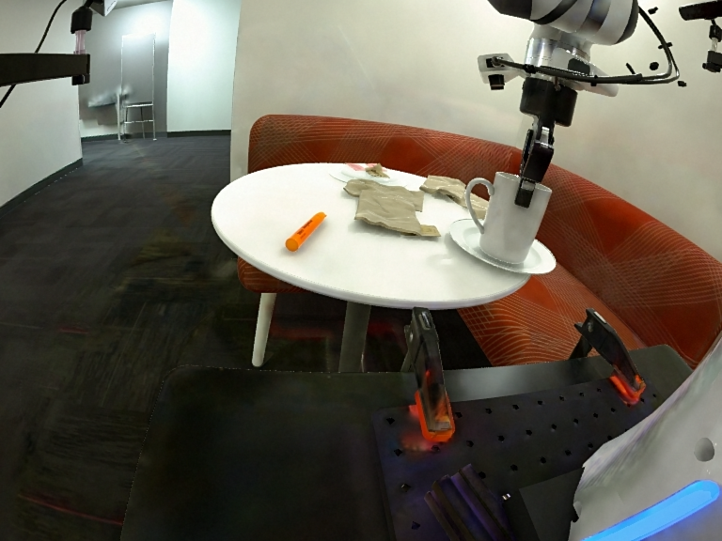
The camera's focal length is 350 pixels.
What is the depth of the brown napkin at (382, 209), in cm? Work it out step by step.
Actual span ≈ 10.7 cm
Endpoints: (358, 203), (417, 218)
Span in the image = √((417 - 358)² + (218 - 203)²) = 61 px
Depth = focal length × actual span / span in the image = 350 × 10.7 / 61 = 61.4 cm
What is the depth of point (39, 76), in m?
0.174
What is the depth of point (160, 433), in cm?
18.9
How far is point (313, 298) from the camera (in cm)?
163.3
